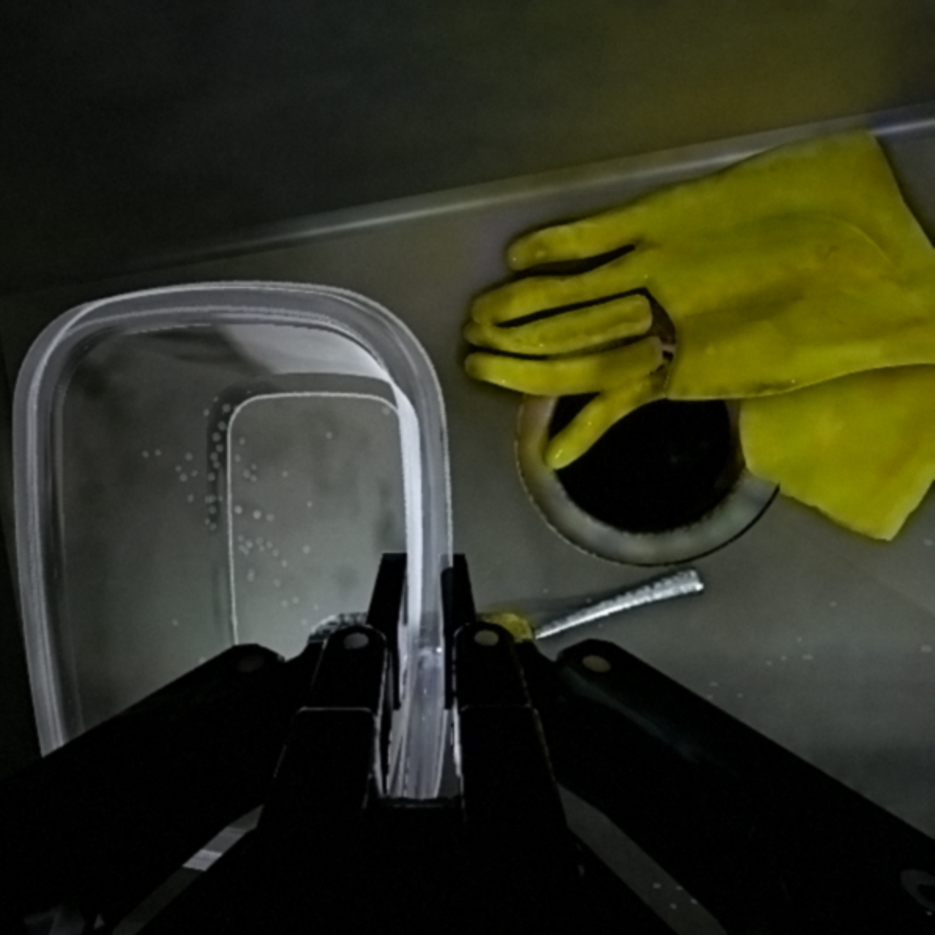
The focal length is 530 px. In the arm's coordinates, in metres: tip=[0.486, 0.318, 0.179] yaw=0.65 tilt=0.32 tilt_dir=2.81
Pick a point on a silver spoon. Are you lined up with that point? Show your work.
Silver spoon: at (682, 581)
Where the gripper would land: (473, 517)
Offset right in the image ≈ 0.099 m
Offset up in the image ≈ -0.027 m
Image right, in the arm's axes = (cos(yaw), sin(yaw)) = (cos(0.65), sin(0.65)) = (0.796, 0.605)
Image up, in the arm's axes = (-sin(yaw), cos(yaw)) = (-0.605, 0.796)
Move = offset right × image right + offset up × image up = 0.099 × (0.796, 0.605) + (-0.027) × (-0.605, 0.796) = (0.095, 0.038) m
Goal = tip + move = (0.486, 0.318) + (0.095, 0.038) = (0.581, 0.356) m
Distance to move = √(0.095² + 0.038²) = 0.102 m
Lined up (within 0.02 m)? 0.102 ≥ 0.02, so no
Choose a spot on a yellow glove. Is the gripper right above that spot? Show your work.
Yellow glove: at (727, 256)
Where the gripper would land: (473, 517)
Offset right in the image ≈ 0.105 m
Offset up in the image ≈ 0.113 m
Image right, in the arm's axes = (cos(yaw), sin(yaw)) = (cos(0.65), sin(0.65)) = (0.796, 0.605)
Image up, in the arm's axes = (-sin(yaw), cos(yaw)) = (-0.605, 0.796)
Move = offset right × image right + offset up × image up = 0.105 × (0.796, 0.605) + 0.113 × (-0.605, 0.796) = (0.015, 0.153) m
Goal = tip + move = (0.486, 0.318) + (0.015, 0.153) = (0.501, 0.471) m
Distance to move = √(0.015² + 0.153²) = 0.154 m
Lined up (within 0.02 m)? 0.154 ≥ 0.02, so no
